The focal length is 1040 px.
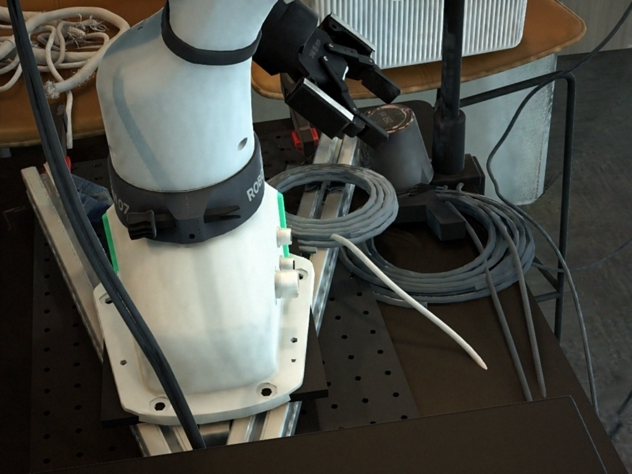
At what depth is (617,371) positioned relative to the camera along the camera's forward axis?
1.862 meters

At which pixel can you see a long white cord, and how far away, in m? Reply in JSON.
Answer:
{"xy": [52, 38], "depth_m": 1.363}

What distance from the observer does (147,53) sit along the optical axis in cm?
71.3

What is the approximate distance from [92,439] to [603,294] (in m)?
1.415

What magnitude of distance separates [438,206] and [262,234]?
0.265 meters

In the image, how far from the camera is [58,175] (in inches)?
25.78

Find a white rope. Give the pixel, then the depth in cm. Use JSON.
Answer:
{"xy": [108, 15], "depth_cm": 143.9}

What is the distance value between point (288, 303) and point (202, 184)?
14.5 cm

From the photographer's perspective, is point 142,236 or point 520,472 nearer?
point 520,472

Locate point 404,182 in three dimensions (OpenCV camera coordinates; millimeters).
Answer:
(89, -54, 1044)

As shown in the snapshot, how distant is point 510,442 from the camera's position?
2.147 ft

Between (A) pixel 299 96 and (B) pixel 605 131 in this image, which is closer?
(A) pixel 299 96

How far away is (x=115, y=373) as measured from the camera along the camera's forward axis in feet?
2.622

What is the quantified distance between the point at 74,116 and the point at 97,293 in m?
0.461

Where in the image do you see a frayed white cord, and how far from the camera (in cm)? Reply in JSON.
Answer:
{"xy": [70, 29], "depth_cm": 141.7}

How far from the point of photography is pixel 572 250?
213.6cm

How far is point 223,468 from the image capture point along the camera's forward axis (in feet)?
2.135

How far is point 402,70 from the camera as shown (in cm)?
132.2

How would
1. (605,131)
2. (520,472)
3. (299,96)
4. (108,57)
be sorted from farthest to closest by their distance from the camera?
(605,131) > (299,96) > (108,57) > (520,472)

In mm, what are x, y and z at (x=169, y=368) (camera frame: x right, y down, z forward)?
(-97, 87, 690)
